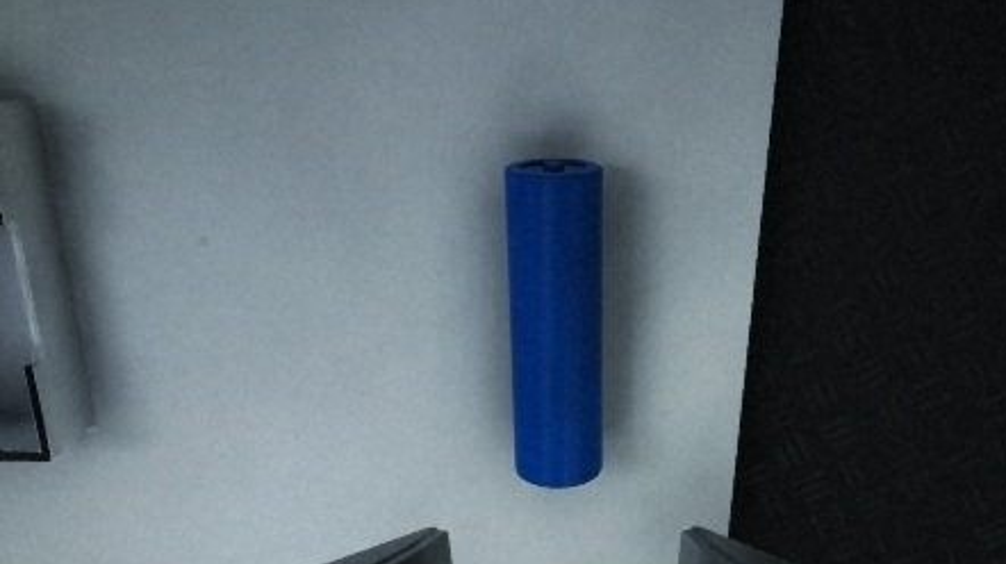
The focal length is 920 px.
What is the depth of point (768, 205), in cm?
14.8
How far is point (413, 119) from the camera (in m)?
0.14
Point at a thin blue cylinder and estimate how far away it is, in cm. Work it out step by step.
Location: (549, 294)
Endpoints: (553, 159), (553, 488)
Span in the image = 488 - 159 = 329 px
Real span ≈ 5.0 cm
Distance from the camera = focal length × real span / span in the image = 920 × 5.0 / 329 = 14.0 cm
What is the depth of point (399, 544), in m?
0.10
